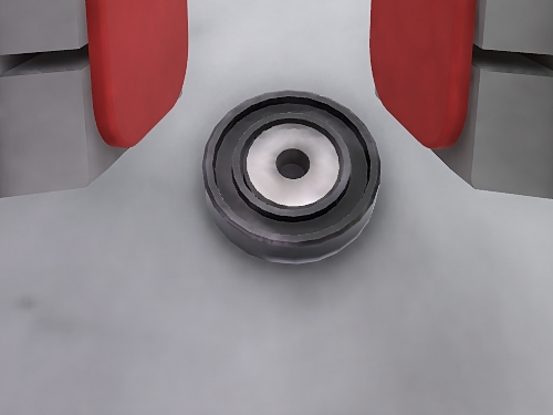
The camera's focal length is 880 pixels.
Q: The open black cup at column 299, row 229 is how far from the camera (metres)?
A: 0.161 metres
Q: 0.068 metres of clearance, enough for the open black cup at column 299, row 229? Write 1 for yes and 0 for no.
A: 1
